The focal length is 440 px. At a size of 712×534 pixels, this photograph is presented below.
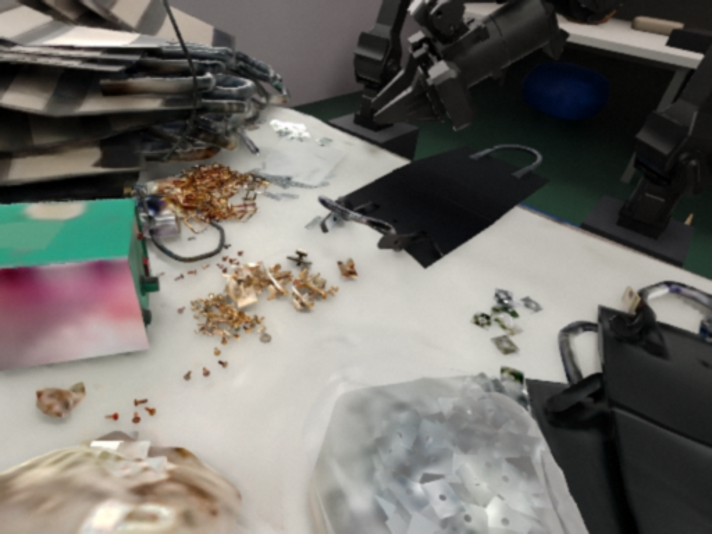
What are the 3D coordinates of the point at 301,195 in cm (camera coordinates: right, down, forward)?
(-7.9, -10.3, 63.4)

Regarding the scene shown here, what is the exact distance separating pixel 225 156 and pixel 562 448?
61.2 centimetres

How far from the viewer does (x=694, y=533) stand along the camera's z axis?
0.27m

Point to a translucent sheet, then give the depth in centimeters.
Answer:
[302,167], 70.1 centimeters

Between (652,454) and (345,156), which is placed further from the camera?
(345,156)

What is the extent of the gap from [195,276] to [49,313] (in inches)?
6.04

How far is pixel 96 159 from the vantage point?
0.52 metres

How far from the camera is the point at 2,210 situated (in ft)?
1.15

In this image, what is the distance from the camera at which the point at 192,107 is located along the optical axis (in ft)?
1.83

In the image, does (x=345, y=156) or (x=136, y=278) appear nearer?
(x=136, y=278)

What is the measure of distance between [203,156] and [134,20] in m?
0.33

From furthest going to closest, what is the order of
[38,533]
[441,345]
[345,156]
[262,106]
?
[262,106], [345,156], [441,345], [38,533]

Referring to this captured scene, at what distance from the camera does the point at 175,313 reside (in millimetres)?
420

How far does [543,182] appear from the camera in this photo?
2.498ft

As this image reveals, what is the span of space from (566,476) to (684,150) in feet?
1.57

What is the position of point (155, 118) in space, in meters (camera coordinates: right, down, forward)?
(-0.263, -0.194, 0.575)

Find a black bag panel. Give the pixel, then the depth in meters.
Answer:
(458, 212), 0.641 meters

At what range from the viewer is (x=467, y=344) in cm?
43.1

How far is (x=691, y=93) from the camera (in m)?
0.56
